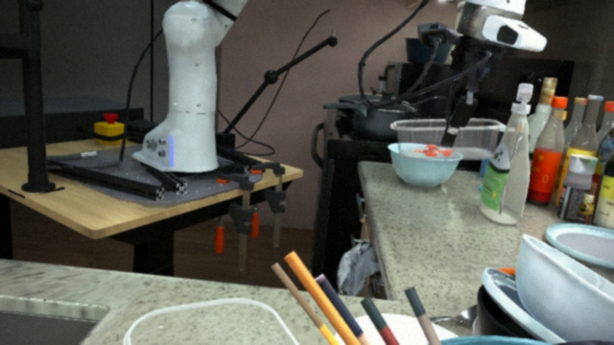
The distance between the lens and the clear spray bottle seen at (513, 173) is 913 mm.
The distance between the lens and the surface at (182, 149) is 1120 mm.
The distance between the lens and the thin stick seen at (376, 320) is 309 mm.
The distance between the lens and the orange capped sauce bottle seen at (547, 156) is 1053 mm.
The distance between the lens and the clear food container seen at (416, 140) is 827 mm.
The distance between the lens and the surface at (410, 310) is 593 mm.
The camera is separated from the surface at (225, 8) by 1102 mm.
